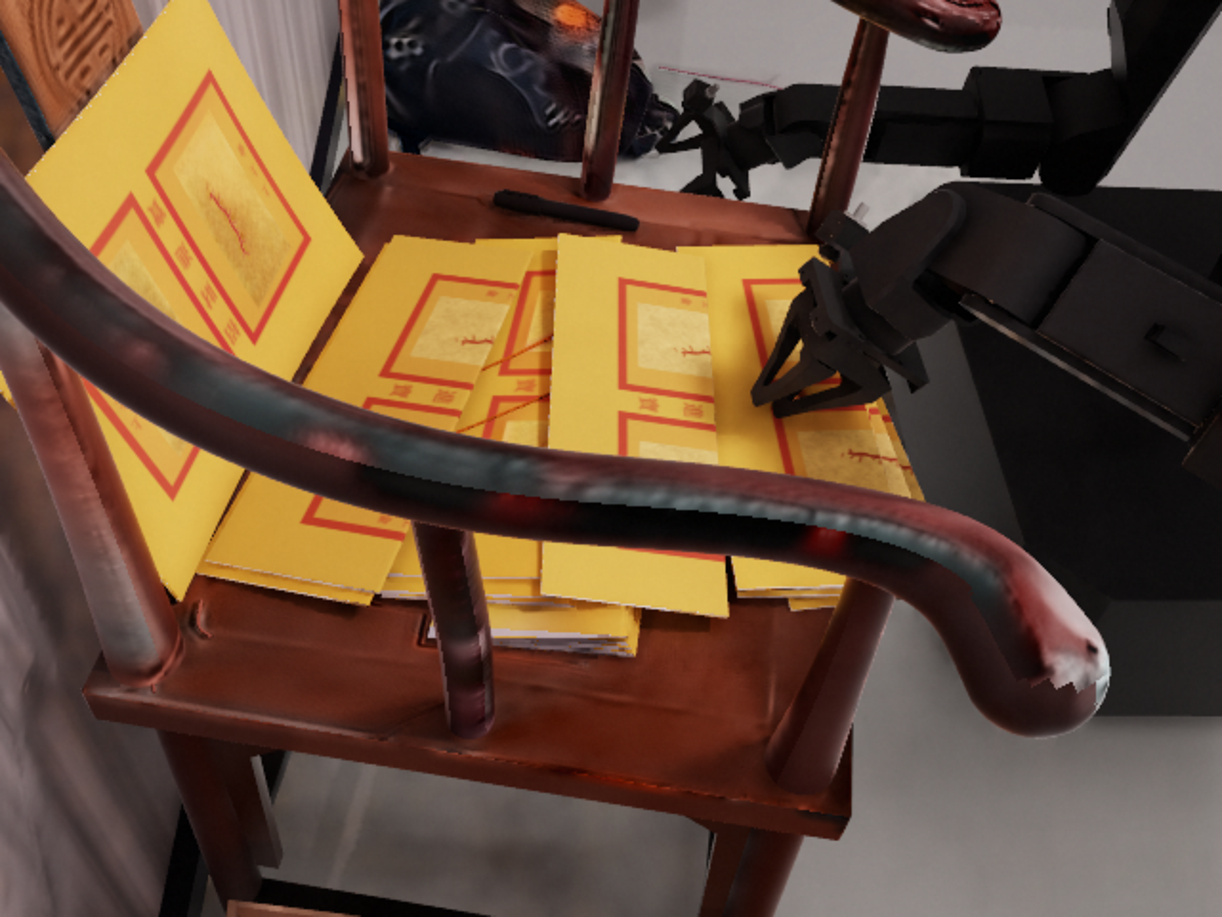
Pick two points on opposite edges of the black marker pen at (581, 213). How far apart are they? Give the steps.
Physical size ≈ 8.4 cm
Opposite edges: (540, 206), (639, 225)
Size in pixels = √((639 - 540)² + (225 - 206)²) = 101 px
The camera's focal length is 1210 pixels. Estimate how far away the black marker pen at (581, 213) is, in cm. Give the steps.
Distance = focal length · physical size / size in pixels = 1210 · 8.4 / 101 = 100.6 cm
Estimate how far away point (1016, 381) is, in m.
1.240
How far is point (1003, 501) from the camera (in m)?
1.156
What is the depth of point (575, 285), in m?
0.914
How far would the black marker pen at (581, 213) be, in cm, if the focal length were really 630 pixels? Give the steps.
Distance = focal length · physical size / size in pixels = 630 · 8.4 / 101 = 52.4 cm
